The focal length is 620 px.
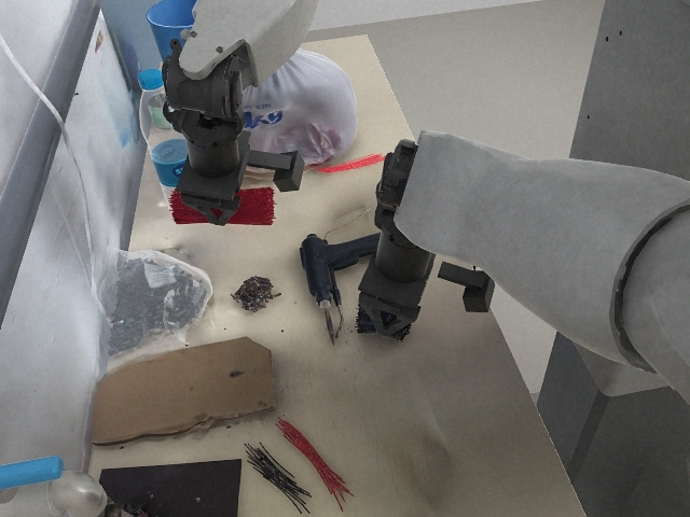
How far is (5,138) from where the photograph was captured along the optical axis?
606mm

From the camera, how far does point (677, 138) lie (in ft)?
1.515

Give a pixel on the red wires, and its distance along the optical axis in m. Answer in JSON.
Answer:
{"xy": [339, 169], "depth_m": 1.016}

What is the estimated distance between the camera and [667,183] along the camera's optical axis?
312 mm

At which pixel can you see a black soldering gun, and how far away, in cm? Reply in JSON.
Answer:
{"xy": [340, 254], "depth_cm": 84.2}

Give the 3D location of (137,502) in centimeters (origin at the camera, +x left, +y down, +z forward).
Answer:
(21.0, 24.7, 62.9)

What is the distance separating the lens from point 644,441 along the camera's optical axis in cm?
78.4

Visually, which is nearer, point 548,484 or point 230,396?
point 548,484

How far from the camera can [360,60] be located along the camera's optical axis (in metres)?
1.289

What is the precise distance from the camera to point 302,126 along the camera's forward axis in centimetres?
97.7

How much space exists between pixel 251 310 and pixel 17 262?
0.336 m

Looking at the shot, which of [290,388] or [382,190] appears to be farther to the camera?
[290,388]

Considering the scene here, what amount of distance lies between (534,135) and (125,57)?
1.599 m

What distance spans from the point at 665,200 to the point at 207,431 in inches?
21.18

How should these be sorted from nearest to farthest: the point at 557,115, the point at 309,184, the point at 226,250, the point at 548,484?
the point at 548,484 < the point at 226,250 < the point at 309,184 < the point at 557,115

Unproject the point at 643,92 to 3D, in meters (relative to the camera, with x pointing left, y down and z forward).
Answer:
(-0.236, -0.132, 0.494)

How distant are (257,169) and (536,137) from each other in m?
1.639

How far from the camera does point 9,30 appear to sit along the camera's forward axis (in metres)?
0.653

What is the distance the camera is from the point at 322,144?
1005 mm
